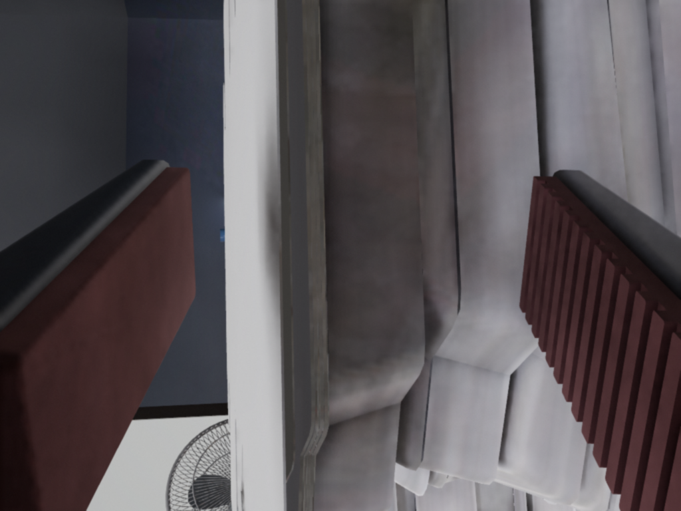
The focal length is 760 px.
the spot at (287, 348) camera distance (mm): 136
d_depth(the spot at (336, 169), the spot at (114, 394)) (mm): 65
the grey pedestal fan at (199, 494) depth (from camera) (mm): 1938
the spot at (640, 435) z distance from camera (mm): 64
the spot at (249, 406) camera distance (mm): 169
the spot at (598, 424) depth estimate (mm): 74
